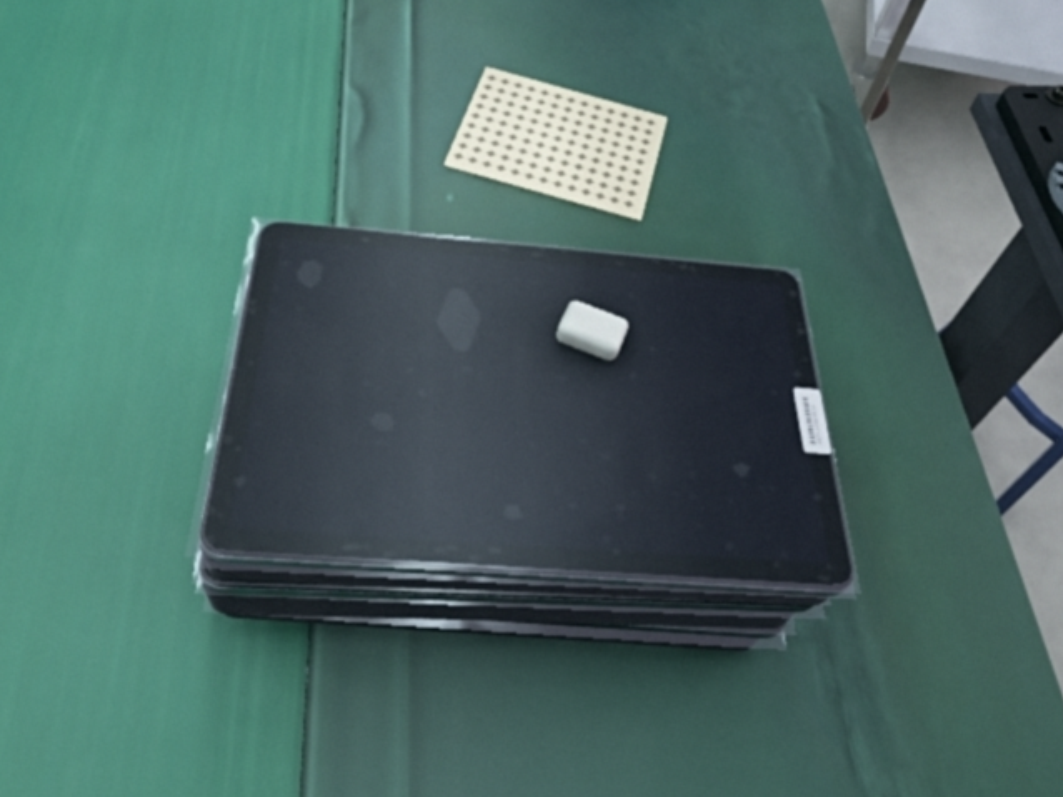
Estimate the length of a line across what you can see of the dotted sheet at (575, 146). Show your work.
Actual span: about 11.9 cm
Edge pixels: (465, 116), (652, 168)
Span in the image = sqrt((652 - 465)^2 + (168 - 116)^2) = 194 px
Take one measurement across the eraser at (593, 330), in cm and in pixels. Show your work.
Actual span: about 2.6 cm
Edge pixels: (561, 318), (621, 341)
Span in the image = sqrt((621 - 561)^2 + (341 - 318)^2) = 64 px
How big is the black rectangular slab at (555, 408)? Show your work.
Actual span: about 24.1 cm
Edge pixels: (218, 392), (827, 422)
Span in the image = sqrt((827 - 218)^2 + (422 - 392)^2) = 610 px
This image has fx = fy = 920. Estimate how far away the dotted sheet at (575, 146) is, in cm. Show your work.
Depth = focal length * actual span / span in the image = 920 * 11.9 / 194 = 56.4 cm
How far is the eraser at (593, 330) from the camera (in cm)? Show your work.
Depth = focal length * actual span / span in the image = 920 * 2.6 / 64 = 37.4 cm
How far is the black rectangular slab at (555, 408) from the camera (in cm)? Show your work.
Depth = focal length * actual span / span in the image = 920 * 24.1 / 610 = 36.3 cm
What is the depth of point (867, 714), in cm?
40.9
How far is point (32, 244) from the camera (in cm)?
49.5
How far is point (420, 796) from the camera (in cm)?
36.8
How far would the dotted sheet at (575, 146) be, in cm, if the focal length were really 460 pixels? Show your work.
Depth = focal length * actual span / span in the image = 460 * 11.9 / 194 = 28.2 cm
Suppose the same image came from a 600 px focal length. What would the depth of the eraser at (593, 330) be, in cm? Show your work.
Depth = focal length * actual span / span in the image = 600 * 2.6 / 64 = 24.4 cm
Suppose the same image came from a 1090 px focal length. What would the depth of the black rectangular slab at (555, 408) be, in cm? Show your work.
Depth = focal length * actual span / span in the image = 1090 * 24.1 / 610 = 43.1 cm
